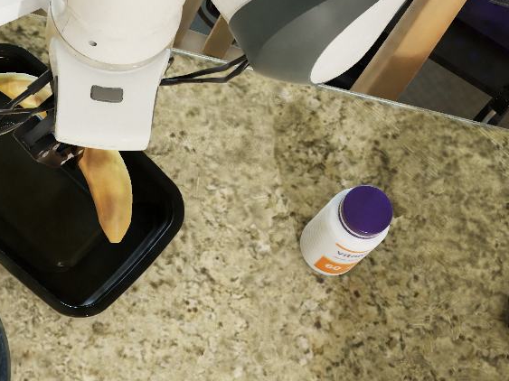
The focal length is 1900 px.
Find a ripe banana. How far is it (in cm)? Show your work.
Position in the image: (116, 201)
Endpoints: (93, 198), (130, 184)
Size in the image = sqrt((130 - 93)^2 + (198 - 184)^2) = 40 px
Real size ≈ 3.1 cm
Depth = focal length * real size / size in the image = 1900 * 3.1 / 40 = 147.2 cm
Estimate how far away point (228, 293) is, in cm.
153.2
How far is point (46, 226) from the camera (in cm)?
152.2
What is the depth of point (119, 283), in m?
1.474
